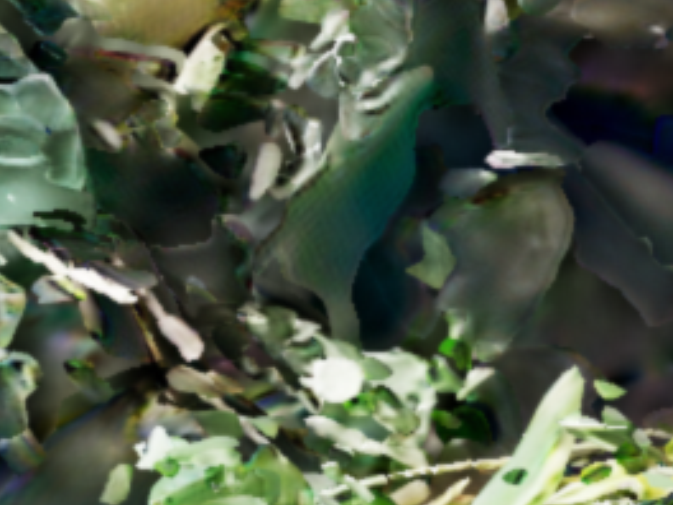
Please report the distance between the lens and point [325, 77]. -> 115.3 centimeters.
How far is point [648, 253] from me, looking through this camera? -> 118.0 centimeters.
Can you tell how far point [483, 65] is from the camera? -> 116.5 centimeters.
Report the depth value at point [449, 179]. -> 115.7 centimeters.
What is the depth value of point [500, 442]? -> 113.7 centimeters.
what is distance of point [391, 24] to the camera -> 116.6 centimeters.
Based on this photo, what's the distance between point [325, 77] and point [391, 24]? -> 2.6 centimeters.
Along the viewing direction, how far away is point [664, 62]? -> 123.2 centimeters.
